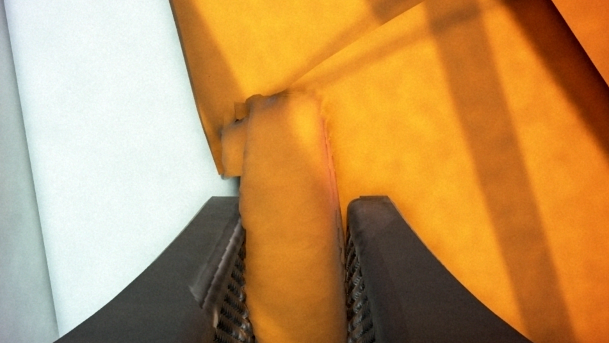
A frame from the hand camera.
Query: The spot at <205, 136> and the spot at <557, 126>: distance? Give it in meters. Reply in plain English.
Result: The distance is about 0.051 metres.
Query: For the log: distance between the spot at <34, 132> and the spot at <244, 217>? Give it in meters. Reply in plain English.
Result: It comes to 0.042 metres.
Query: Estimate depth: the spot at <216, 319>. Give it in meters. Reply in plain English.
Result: 0.079 metres or so.
